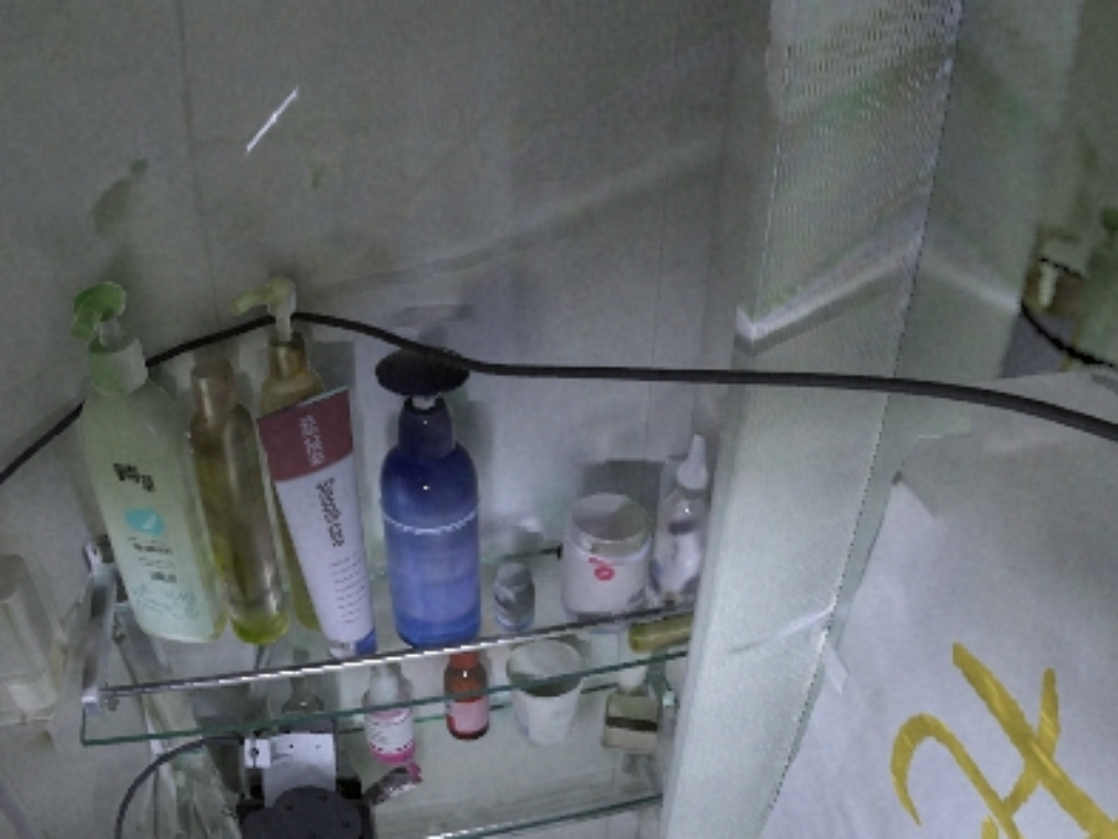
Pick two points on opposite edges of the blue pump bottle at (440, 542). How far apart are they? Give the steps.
Physical size ~ 6.3 cm
Opposite edges: (384, 545), (480, 541)
Size in the image = sqrt((480 - 384)**2 + (545 - 541)**2) = 96 px
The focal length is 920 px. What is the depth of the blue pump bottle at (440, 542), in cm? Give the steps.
Distance from the camera = focal length * physical size / size in the image = 920 * 6.3 / 96 = 60.4 cm
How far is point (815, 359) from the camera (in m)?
0.426
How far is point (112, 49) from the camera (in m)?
0.451
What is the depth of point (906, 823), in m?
0.458
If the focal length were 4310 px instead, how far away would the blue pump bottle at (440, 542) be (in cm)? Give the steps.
Distance from the camera = focal length * physical size / size in the image = 4310 * 6.3 / 96 = 282.8 cm
